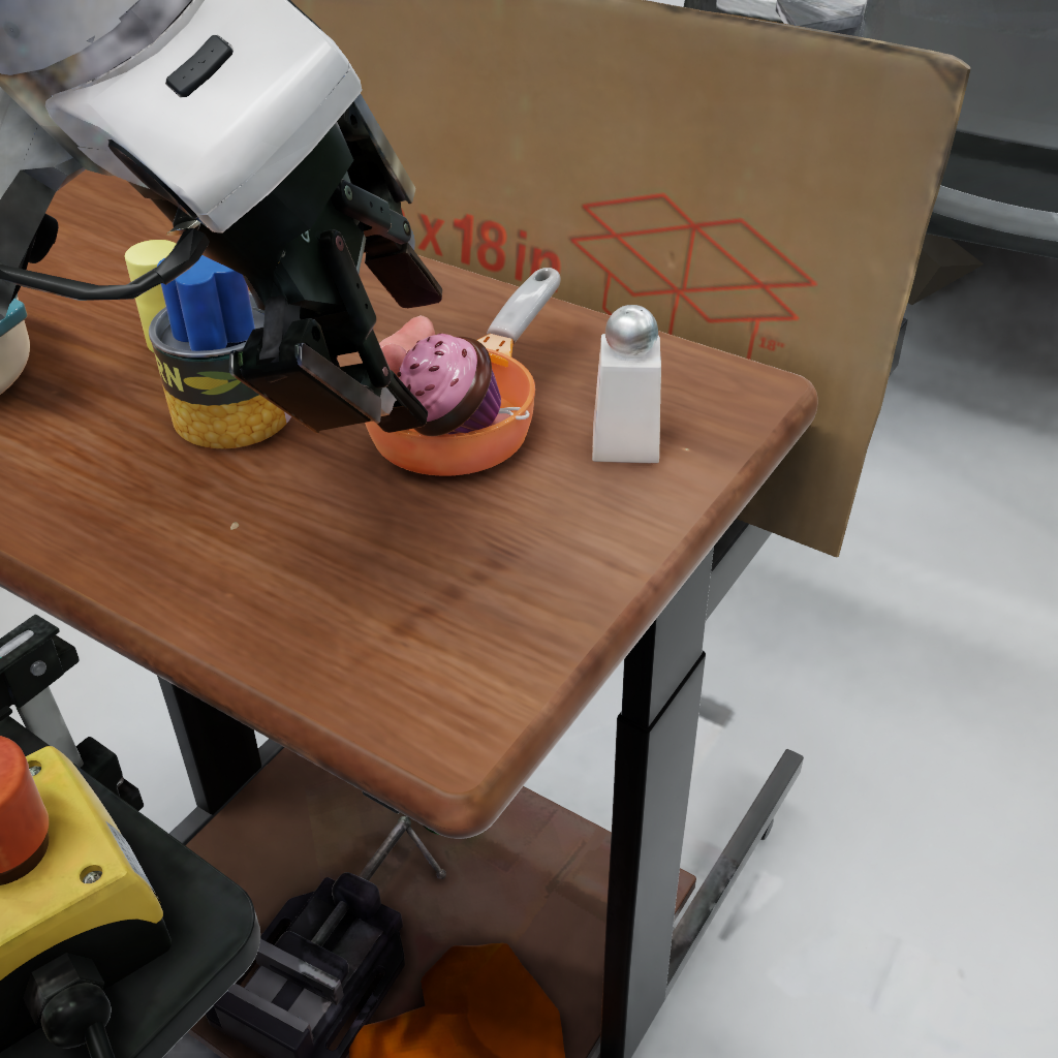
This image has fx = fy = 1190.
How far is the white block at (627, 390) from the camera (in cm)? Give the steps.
Actual size: about 8.2 cm
Edge pixels: (625, 462), (631, 304)
Size in the image = sqrt((631 - 625)^2 + (462 - 304)^2) = 158 px
Distance from the camera = focal length * actual size / size in the image = 1190 * 8.2 / 158 = 61.8 cm
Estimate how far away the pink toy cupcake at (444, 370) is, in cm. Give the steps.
Actual size: about 4.8 cm
Edge pixels: (435, 334), (461, 432)
Size in the image = sqrt((461 - 435)^2 + (432 - 334)^2) = 101 px
Distance from the camera = focal length * actual size / size in the image = 1190 * 4.8 / 101 = 56.6 cm
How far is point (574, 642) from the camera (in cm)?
51.0
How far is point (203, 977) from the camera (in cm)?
44.5
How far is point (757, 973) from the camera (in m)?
1.195
